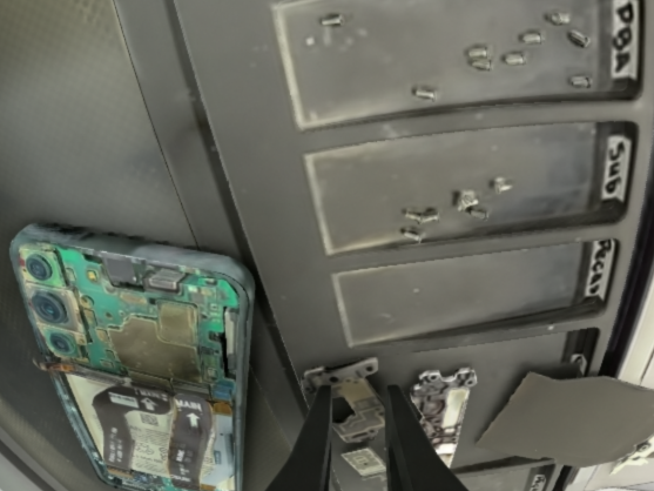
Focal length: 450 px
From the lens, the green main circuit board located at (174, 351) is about twelve centimetres away.
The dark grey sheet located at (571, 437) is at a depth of fourteen centimetres.
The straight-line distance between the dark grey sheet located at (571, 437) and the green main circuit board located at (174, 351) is fourteen centimetres.
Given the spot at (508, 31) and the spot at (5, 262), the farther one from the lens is the spot at (5, 262).
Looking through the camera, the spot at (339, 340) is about twelve centimetres away.
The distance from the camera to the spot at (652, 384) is twelve centimetres.
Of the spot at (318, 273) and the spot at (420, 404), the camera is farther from the spot at (420, 404).
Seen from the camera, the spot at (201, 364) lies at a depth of twelve centimetres.
